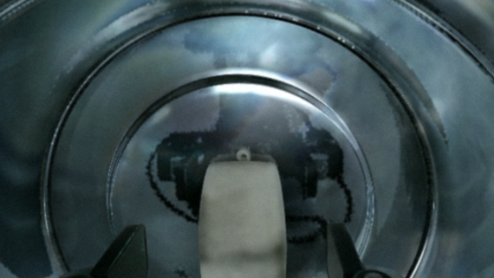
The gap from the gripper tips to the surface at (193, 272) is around 5.2 cm.
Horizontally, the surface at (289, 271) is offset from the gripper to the right.
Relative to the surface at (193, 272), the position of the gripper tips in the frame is higher.
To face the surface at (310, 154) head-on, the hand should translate 3.1 cm to the right and 2.9 cm up.
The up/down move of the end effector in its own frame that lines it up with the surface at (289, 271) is 3.2 cm down.
